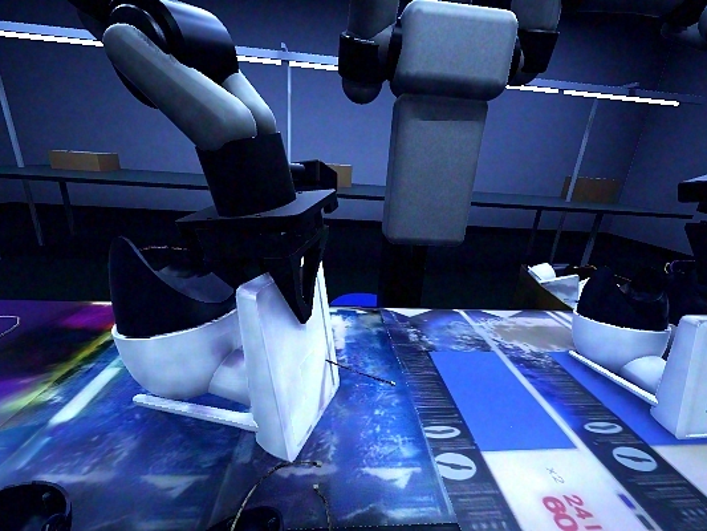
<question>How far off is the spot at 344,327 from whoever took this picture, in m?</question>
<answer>About 0.549m.</answer>
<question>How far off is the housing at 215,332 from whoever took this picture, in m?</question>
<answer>About 0.273m.</answer>
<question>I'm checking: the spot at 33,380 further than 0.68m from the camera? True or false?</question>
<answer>False.</answer>
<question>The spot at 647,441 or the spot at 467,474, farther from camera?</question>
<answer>The spot at 647,441.</answer>
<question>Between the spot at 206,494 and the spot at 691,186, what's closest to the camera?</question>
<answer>The spot at 206,494.</answer>
